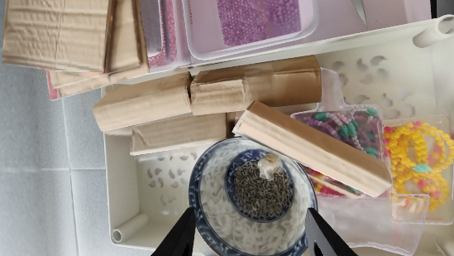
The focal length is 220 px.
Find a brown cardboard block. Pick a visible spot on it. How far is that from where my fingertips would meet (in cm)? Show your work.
Where the fingertips would meet: at (250, 214), depth ≈ 12.0 cm
Brown cardboard block: at (257, 128), depth ≈ 16.8 cm
Forward = object depth - fingertip depth = 16.8 - 12.0 = 4.8 cm
Right of the fingertips ≈ 0.7 cm
Down from the fingertips ≈ -4.1 cm
Straight-line distance = sqrt(forward^2 + right^2 + down^2) = sqrt(4.8^2 + 0.7^2 + (-4.1)^2) = 6.4 cm
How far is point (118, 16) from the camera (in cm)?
17.3
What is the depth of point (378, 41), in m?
0.20
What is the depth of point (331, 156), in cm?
16.0
